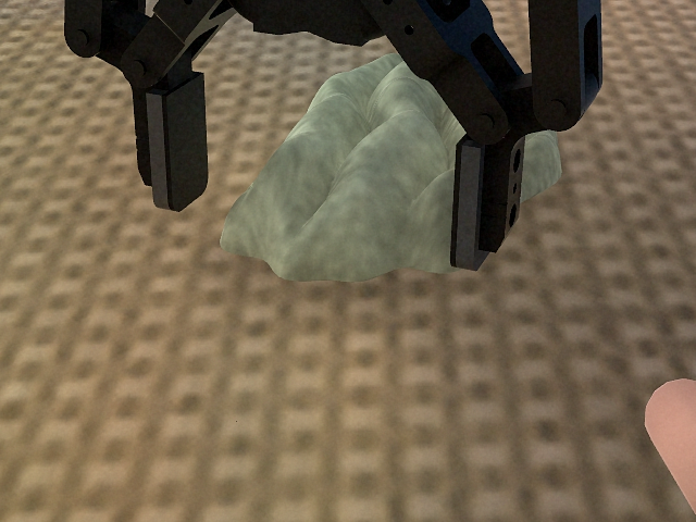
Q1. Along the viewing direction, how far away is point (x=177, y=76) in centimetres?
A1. 36.2

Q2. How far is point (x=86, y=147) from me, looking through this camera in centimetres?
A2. 45.4

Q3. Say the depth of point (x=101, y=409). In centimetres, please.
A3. 31.1

